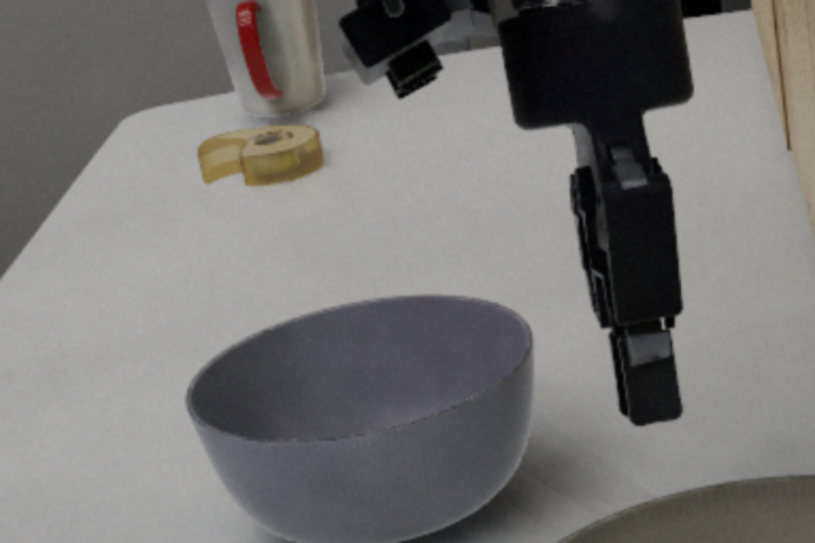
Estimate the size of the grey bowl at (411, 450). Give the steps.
Physical span: about 15.4 cm
Edge pixels: (210, 463), (534, 382)
Span in the image = sqrt((534 - 210)^2 + (463 - 382)^2) = 334 px
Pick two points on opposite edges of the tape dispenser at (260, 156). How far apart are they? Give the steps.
Physical span: about 9.2 cm
Edge pixels: (200, 164), (322, 148)
Span in the image = sqrt((322 - 200)^2 + (164 - 148)^2) = 123 px
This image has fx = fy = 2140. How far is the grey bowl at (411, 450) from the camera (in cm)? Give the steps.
Depth = focal length * physical span / span in the image = 2140 * 15.4 / 334 = 98.7 cm
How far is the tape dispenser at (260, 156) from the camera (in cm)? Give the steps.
Depth = focal length * physical span / span in the image = 2140 * 9.2 / 123 = 160.1 cm
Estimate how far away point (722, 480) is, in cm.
102.3
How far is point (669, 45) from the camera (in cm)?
85.1
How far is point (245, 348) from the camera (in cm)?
107.2
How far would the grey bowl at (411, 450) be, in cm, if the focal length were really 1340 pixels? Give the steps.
Depth = focal length * physical span / span in the image = 1340 * 15.4 / 334 = 61.8 cm
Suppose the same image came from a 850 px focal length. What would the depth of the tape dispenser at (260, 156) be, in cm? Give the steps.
Depth = focal length * physical span / span in the image = 850 * 9.2 / 123 = 63.6 cm
